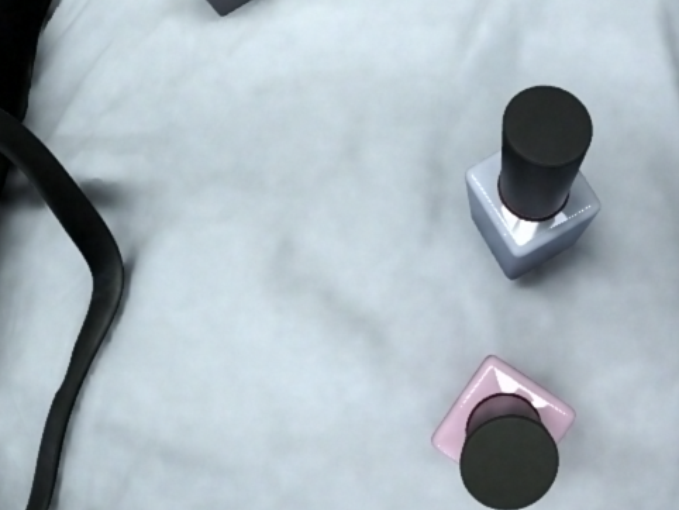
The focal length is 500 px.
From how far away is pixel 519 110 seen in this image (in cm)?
8.3

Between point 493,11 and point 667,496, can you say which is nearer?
point 667,496

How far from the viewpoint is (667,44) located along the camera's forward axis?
14.9 cm

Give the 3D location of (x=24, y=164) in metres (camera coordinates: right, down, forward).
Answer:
(-0.110, -0.033, 0.147)

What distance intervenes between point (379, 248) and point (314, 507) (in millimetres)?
95

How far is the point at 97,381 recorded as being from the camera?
19.7 cm

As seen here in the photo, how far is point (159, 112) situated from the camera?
0.702 feet

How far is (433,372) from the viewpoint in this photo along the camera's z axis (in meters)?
0.15

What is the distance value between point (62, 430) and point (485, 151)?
0.21 m

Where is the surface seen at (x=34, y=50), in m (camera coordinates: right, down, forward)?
(-0.195, -0.132, 0.256)

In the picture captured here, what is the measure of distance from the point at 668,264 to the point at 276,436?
0.486 feet

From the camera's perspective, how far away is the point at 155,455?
17.9 cm

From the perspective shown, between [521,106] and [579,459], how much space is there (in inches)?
4.57

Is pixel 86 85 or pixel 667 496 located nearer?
pixel 667 496

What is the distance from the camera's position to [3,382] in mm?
216

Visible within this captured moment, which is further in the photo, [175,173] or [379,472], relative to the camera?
[175,173]

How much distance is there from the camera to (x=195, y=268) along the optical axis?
0.19 meters
